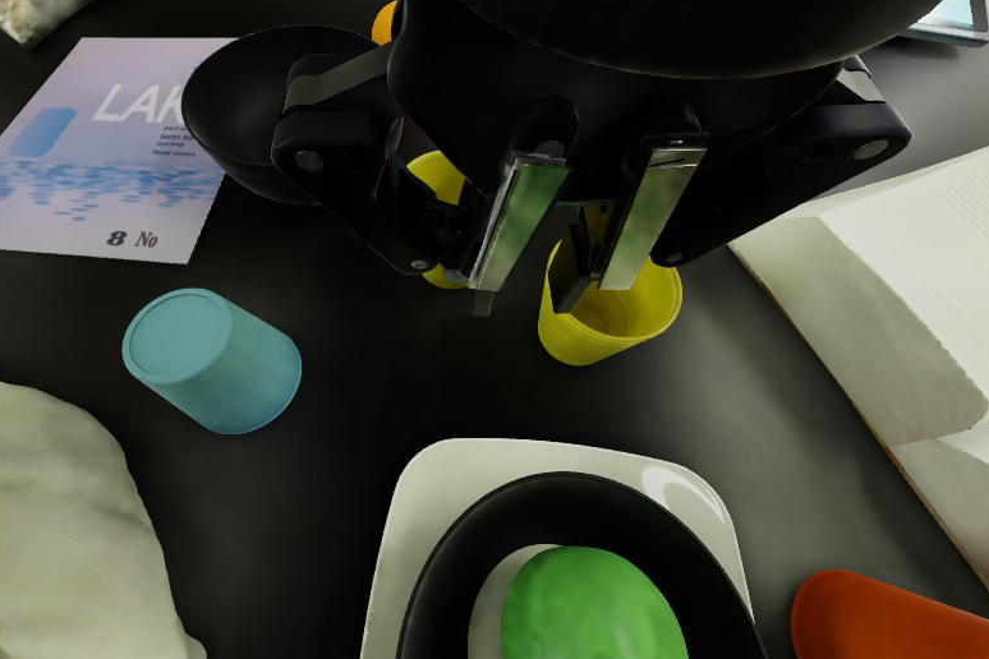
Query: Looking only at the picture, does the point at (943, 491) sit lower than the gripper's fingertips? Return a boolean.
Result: True.
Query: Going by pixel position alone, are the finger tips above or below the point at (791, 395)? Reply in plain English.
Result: The finger tips appear above the point at (791, 395) in the frame.
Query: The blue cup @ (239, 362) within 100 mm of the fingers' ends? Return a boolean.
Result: false
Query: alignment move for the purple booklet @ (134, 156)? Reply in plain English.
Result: Needs 326 mm to the left and 203 mm up to point at the purple booklet @ (134, 156).
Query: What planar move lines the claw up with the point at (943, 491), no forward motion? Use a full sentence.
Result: Move the gripper 277 mm to the right and 78 mm down.
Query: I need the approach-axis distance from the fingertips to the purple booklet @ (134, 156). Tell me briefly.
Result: 125 mm from the fingertips.
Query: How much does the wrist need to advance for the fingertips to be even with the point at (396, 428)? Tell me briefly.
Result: Looks like 126 mm.
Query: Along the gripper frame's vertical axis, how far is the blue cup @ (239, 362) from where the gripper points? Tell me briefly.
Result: It's 13 mm down.
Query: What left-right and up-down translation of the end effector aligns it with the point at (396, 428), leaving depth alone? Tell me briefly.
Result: 67 mm to the left and 40 mm down, roughly.
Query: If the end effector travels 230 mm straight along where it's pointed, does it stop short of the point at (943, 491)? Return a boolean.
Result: false
